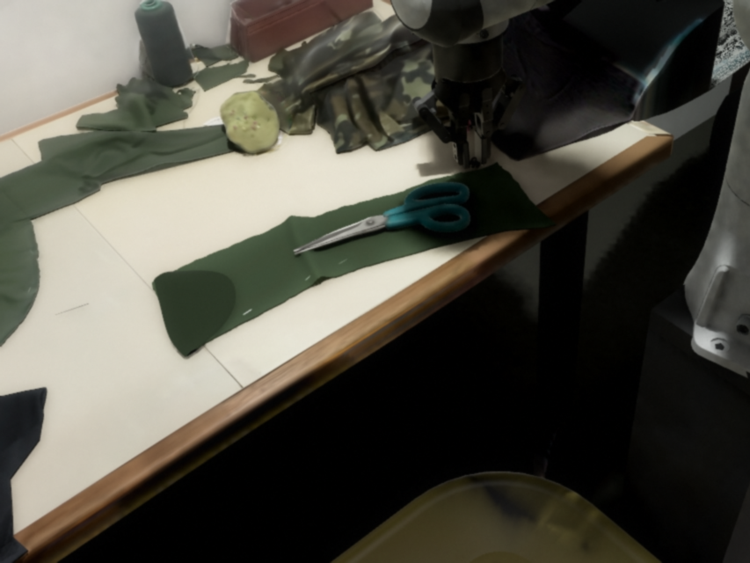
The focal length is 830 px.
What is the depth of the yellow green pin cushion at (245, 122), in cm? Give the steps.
Physical span ≈ 6.6 cm
Opposite edges: (225, 129), (276, 112)
Span in the image = sqrt((276 - 225)^2 + (129 - 112)^2) = 54 px
Depth = focal length * physical span / span in the image = 830 * 6.6 / 54 = 101.4 cm
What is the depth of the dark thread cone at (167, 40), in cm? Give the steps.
Physical span ≈ 5.6 cm
Opposite edges: (144, 48), (184, 35)
Span in the image = sqrt((184 - 144)^2 + (48 - 35)^2) = 42 px
Depth = focal length * physical span / span in the image = 830 * 5.6 / 42 = 110.7 cm
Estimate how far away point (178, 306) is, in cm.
82.7
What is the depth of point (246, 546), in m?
1.468
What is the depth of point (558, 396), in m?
1.323
